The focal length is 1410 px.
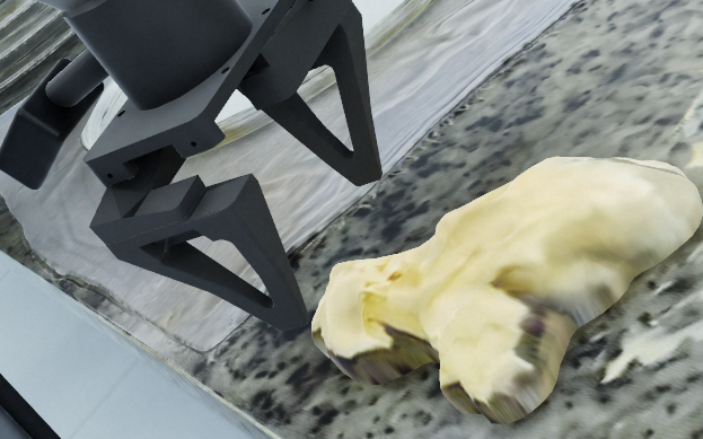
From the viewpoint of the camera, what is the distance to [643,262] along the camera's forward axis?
532mm

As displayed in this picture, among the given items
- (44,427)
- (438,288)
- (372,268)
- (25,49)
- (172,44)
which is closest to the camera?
(172,44)

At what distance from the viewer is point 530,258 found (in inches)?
20.89

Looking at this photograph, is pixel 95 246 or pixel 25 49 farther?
pixel 25 49

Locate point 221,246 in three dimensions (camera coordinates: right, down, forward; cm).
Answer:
(-7.1, 1.5, 76.5)

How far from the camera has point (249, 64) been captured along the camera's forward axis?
0.524m

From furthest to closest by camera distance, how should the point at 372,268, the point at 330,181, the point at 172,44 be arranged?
the point at 330,181, the point at 372,268, the point at 172,44

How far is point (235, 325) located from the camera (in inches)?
27.03

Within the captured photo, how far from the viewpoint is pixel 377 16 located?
902 millimetres

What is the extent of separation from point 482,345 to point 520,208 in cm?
6.8

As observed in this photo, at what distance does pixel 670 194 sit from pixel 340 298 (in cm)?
14.4

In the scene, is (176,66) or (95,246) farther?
(95,246)

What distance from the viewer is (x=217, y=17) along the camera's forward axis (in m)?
0.523

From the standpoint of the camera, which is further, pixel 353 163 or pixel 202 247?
pixel 202 247

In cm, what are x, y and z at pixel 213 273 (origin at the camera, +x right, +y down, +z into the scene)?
(-5.4, 2.1, 54.6)

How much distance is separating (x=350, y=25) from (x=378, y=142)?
18.0 centimetres

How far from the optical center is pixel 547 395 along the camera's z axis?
0.509m

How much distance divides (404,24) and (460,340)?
37.4 cm

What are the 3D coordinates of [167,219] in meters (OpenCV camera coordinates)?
(-0.067, 0.000, 0.510)

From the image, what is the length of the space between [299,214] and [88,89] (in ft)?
0.636

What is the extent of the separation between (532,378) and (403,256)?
0.104m

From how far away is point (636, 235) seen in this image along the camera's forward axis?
0.528 m

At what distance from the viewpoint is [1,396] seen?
0.978m
